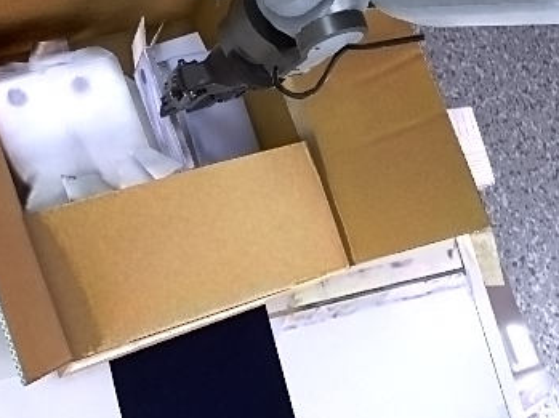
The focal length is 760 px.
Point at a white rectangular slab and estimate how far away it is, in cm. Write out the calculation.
Pixel: (104, 106)
Edge pixels: (68, 135), (135, 111)
Apparent size = √((135 − 68)² + (135 − 111)²) = 71 px
Actual size ≈ 7.7 cm
Depth = focal length × actual size / apparent size = 760 × 7.7 / 71 = 82.4 cm
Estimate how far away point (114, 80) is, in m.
0.816
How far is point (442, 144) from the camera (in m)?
0.747
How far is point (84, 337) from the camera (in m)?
0.696
